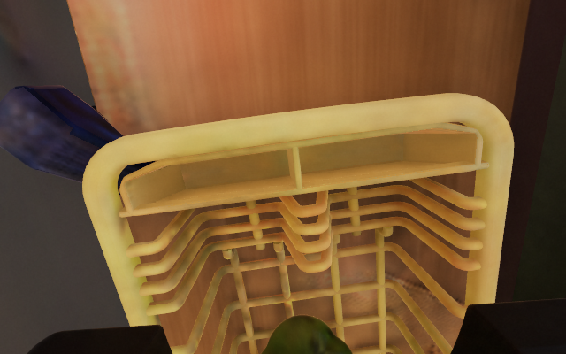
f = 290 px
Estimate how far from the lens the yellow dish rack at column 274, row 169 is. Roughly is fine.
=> about 13 cm
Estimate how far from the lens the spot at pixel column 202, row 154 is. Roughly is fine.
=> about 8 cm
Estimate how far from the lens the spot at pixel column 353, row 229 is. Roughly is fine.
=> about 14 cm
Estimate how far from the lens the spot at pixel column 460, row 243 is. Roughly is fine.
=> about 10 cm
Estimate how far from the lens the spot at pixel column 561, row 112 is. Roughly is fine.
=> about 11 cm
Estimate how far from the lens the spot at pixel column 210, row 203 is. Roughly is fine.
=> about 9 cm
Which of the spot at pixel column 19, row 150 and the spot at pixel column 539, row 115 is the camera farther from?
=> the spot at pixel column 539, row 115
